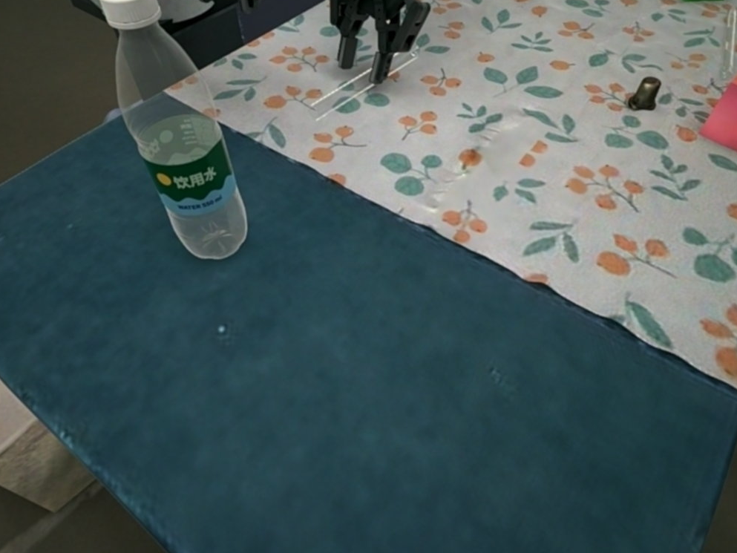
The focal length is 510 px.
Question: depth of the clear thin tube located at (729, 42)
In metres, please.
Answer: About 0.687 m.

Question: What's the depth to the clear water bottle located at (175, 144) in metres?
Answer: About 0.366 m.

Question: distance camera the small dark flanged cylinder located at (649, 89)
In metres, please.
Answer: About 0.593 m.

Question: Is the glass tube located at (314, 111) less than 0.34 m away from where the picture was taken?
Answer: Nope.

